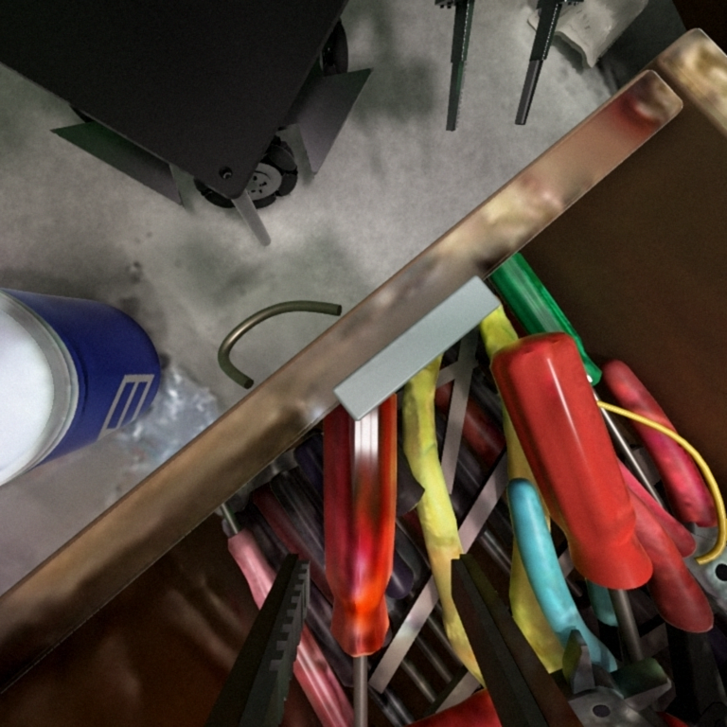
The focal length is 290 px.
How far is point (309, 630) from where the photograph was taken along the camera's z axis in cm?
12.1

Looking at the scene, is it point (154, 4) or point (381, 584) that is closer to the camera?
point (381, 584)

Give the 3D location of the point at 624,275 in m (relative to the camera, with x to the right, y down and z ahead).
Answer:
(0.097, -0.032, 0.109)

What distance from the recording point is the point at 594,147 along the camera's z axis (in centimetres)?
6.6

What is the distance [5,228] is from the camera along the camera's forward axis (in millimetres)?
555

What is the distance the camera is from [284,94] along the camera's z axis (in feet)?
0.959

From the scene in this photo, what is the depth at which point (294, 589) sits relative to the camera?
0.076 meters

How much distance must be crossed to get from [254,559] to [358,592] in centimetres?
5.0

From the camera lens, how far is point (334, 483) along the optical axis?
94 millimetres

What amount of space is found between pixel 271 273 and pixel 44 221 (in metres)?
0.429

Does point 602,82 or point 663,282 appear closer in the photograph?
point 663,282

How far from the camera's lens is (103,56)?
0.271 metres

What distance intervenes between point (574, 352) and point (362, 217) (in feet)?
2.066

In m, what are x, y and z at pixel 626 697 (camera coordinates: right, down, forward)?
(0.083, 0.105, 0.092)

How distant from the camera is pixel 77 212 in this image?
0.568 metres

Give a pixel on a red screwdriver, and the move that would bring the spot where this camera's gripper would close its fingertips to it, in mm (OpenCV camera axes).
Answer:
(360, 543), offset (-6, -7, 4)

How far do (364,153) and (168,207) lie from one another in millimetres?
418

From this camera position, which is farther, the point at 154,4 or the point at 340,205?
the point at 340,205
